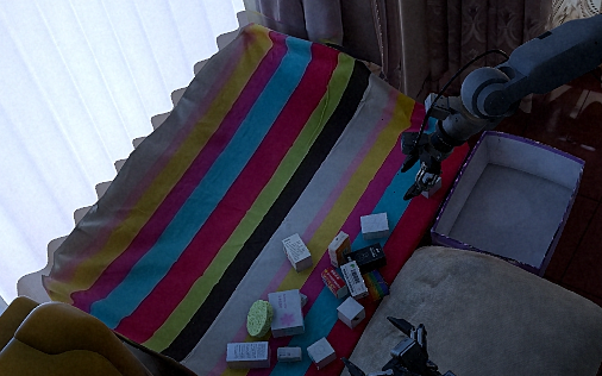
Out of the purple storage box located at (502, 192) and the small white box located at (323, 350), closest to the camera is the small white box.
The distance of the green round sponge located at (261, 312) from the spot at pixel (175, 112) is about 1.8 feet.
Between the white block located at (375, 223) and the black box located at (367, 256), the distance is 0.3 feet.
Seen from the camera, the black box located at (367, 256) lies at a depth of 6.6 feet.
